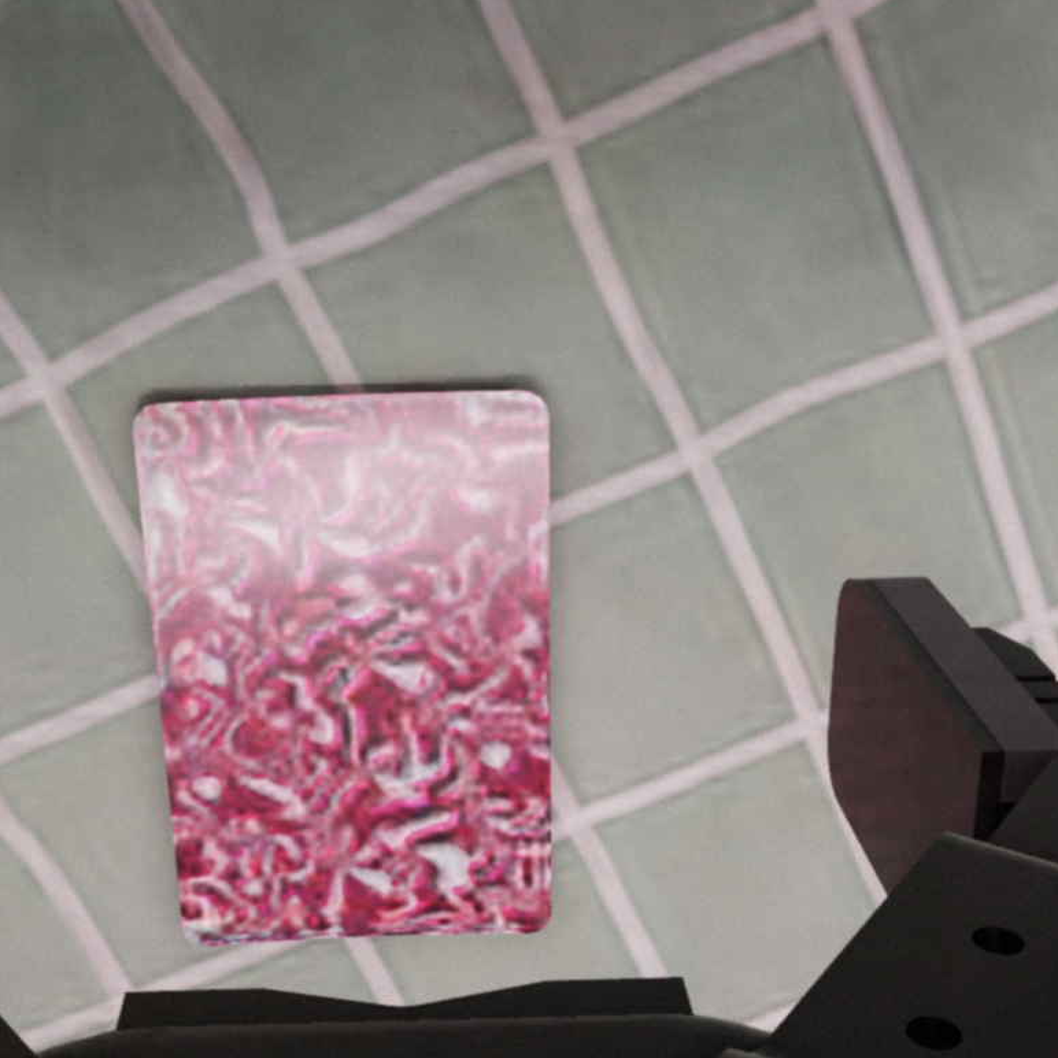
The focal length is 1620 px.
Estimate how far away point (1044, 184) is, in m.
0.214
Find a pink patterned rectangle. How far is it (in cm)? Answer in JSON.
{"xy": [261, 518], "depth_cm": 22.6}
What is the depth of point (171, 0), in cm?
20.4
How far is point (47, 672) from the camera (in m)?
0.237
